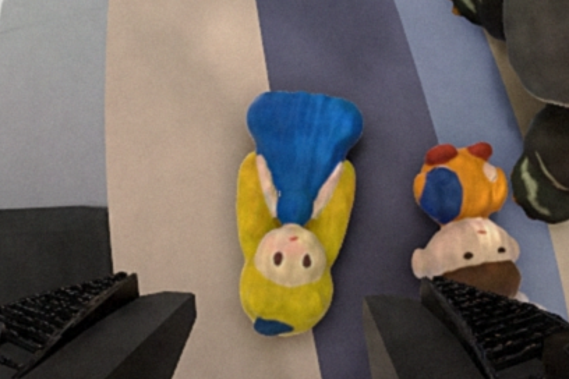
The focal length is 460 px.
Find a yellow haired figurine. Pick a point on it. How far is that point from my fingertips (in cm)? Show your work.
Where the fingertips would meet: pixel (279, 302), depth ≈ 12.8 cm
Yellow haired figurine: pixel (290, 237), depth ≈ 16.6 cm
Ahead = object depth − fingertip depth = 16.6 − 12.8 = 3.8 cm
Right of the fingertips ≈ 0.2 cm
Down from the fingertips ≈ -1.3 cm
Distance = √(ahead² + right² + down²) = √(3.8² + 0.2² + (-1.3)²) = 4.0 cm
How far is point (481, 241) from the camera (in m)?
0.171
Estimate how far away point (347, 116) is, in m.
0.186
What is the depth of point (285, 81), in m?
0.216
